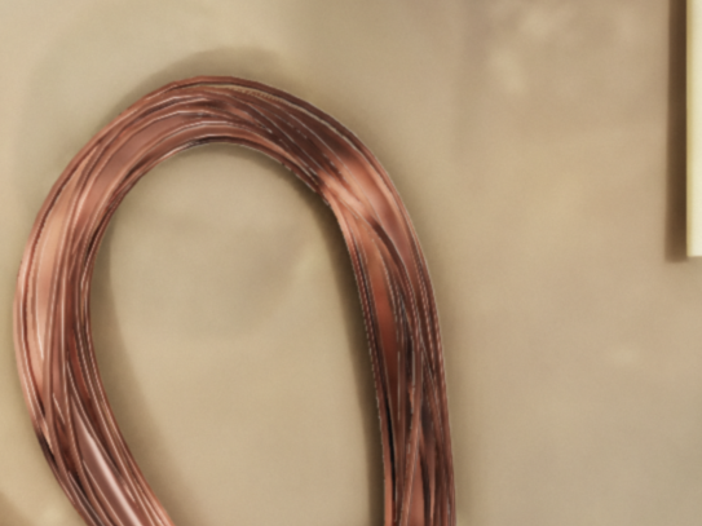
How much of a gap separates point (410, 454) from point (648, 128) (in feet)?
0.233

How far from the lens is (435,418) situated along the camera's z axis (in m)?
0.153

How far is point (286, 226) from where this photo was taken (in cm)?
16.7

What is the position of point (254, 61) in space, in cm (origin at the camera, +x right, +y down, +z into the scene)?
(-1.8, -3.7, 16.8)

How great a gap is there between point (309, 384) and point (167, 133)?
5.0cm

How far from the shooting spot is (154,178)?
170 millimetres

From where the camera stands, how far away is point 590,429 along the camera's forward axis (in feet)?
0.527

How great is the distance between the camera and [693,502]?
15.9 cm

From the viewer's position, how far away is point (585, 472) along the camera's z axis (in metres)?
0.161

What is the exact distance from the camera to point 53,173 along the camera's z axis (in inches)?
6.75

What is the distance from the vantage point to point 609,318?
0.161 metres

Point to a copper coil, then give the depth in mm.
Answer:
[394, 341], 155 mm

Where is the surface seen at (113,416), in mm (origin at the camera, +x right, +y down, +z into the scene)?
(-40, 26, 163)

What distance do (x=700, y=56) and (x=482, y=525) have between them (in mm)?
90

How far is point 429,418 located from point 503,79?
61 millimetres
